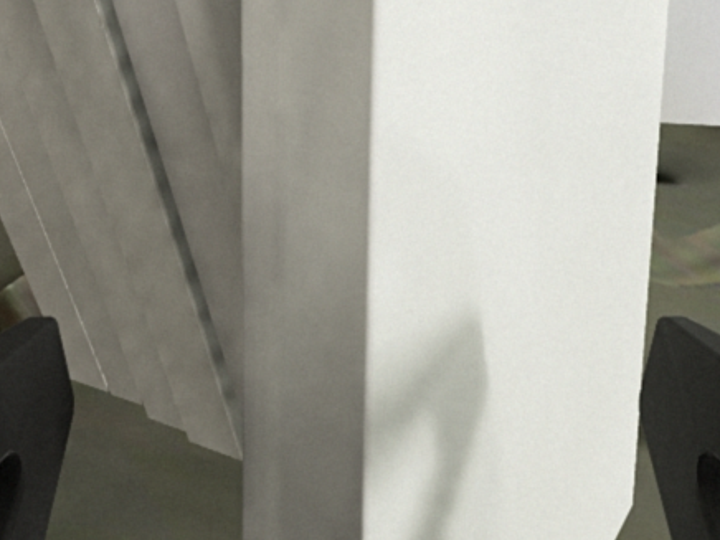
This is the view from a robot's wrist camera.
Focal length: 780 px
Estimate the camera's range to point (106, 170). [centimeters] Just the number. 13.9
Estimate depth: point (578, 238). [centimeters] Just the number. 13.2
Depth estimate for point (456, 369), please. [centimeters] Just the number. 9.4
